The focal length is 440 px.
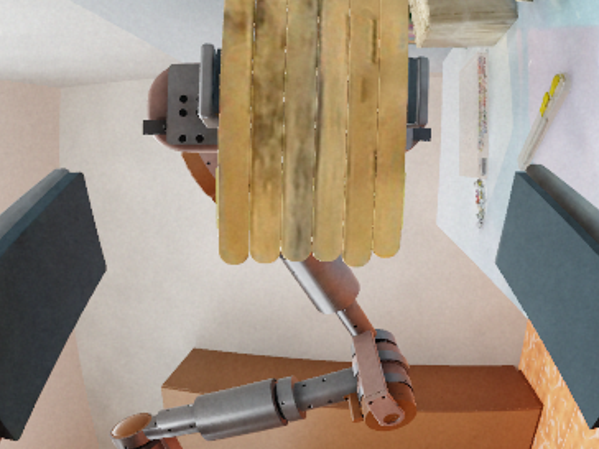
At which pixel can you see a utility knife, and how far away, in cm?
(548, 109), 34.2 cm

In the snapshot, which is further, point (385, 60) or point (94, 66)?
point (94, 66)

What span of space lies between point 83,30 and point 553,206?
55.38 inches

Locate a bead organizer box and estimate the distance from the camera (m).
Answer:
(469, 153), 0.617 m

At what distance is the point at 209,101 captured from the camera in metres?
0.125

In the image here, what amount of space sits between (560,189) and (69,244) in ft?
0.270

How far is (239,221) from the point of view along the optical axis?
5.28 inches

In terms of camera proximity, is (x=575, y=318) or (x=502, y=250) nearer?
(x=575, y=318)

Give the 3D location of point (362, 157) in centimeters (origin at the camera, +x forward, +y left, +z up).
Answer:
(13.5, -1.9, 2.1)

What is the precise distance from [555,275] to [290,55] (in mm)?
98

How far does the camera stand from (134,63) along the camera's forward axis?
5.622ft

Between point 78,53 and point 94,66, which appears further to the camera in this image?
point 94,66

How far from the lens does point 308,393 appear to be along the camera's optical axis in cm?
52.3

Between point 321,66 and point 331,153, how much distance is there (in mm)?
27

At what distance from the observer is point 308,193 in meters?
0.135

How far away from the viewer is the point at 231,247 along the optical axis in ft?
0.444

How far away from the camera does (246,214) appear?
134 mm

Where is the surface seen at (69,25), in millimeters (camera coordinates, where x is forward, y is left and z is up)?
(1070, 664, 571)

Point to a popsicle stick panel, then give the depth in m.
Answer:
(329,196), 0.136 m

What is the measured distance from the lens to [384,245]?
0.461ft
